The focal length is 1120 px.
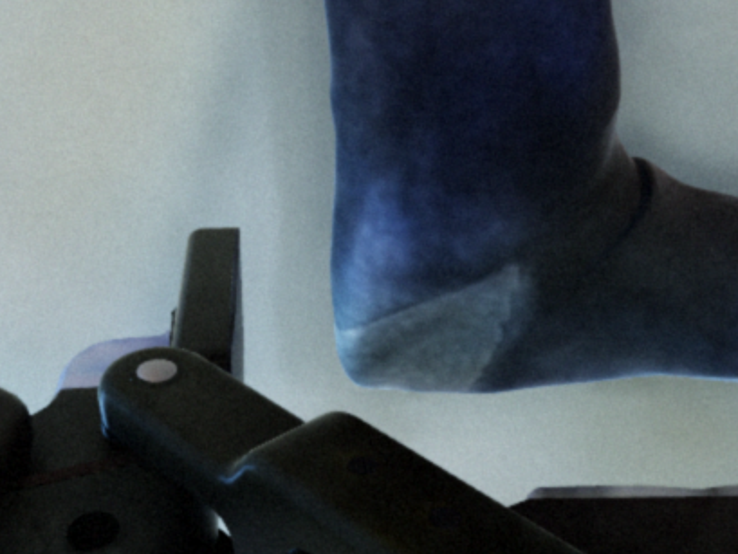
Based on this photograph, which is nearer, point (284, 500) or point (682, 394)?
point (284, 500)

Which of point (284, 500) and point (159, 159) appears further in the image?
point (159, 159)

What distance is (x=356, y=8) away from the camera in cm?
22.3

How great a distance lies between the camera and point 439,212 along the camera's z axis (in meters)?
0.241

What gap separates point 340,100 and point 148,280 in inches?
3.56

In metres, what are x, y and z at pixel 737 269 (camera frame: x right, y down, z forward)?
(0.083, -0.002, 0.259)

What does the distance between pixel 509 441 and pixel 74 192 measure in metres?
0.144

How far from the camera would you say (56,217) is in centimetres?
29.1

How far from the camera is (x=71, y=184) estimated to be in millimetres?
286

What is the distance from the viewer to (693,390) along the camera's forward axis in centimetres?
32.3

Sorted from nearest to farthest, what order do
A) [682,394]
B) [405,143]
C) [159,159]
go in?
[405,143] → [159,159] → [682,394]

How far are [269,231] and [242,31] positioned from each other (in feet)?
0.182

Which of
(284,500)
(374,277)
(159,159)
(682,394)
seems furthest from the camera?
(682,394)

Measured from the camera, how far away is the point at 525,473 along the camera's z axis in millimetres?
339

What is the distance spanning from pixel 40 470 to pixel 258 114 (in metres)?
0.179

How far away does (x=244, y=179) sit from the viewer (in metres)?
0.286

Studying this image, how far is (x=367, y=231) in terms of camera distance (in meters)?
0.250

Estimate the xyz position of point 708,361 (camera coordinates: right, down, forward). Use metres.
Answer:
(0.080, 0.020, 0.269)

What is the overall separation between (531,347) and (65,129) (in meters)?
0.127

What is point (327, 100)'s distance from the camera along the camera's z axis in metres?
0.274

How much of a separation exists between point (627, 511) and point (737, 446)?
253 millimetres

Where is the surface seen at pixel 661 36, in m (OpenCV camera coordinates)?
(0.069, -0.057, 0.267)

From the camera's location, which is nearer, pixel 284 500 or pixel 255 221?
pixel 284 500
